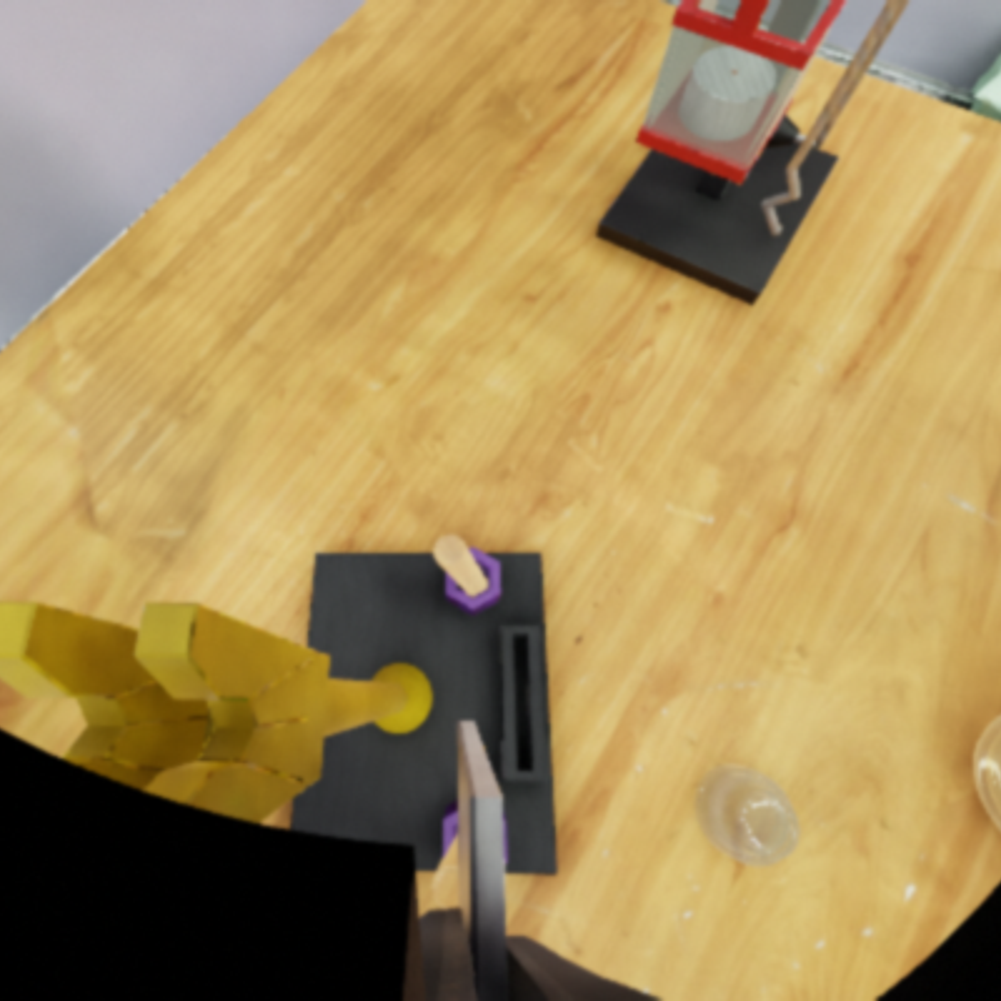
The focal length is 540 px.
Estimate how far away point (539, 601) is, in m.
0.274
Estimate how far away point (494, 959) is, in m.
0.075
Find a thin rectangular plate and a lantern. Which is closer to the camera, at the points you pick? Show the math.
Thin rectangular plate: at (484, 912), depth ≈ 7.6 cm
Lantern: at (719, 131), depth ≈ 20.8 cm
Depths: 7.6 < 20.8
Closer to the camera: thin rectangular plate
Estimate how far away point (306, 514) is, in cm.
30.9
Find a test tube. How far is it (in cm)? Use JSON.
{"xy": [464, 561], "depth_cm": 20.7}
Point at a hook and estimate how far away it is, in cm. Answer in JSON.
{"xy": [794, 181], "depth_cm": 29.5}
